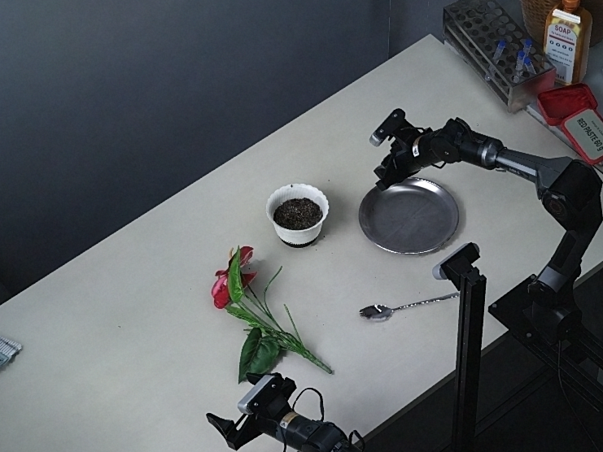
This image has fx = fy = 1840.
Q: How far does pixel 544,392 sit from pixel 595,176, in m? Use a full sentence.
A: Between pixel 595,176 and pixel 544,392, the distance is 0.49 metres.
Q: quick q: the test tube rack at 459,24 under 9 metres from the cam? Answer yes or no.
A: yes
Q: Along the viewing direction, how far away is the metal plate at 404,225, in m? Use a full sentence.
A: The range from the camera to the metal plate at 404,225 is 3.70 metres.
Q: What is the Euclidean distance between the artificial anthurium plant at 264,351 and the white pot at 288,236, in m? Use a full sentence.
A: A string stretched from the artificial anthurium plant at 264,351 to the white pot at 288,236 would measure 0.27 metres.
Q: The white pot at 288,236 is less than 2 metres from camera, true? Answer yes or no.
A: no
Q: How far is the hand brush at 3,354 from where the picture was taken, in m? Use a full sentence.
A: Relative to the camera, the hand brush at 3,354 sits at a depth of 3.50 metres.
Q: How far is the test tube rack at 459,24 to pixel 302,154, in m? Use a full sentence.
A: The estimated distance from pixel 302,154 to the test tube rack at 459,24 is 0.45 metres.
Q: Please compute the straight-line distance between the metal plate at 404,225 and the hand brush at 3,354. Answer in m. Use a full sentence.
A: Between the metal plate at 404,225 and the hand brush at 3,354, the distance is 0.84 metres.
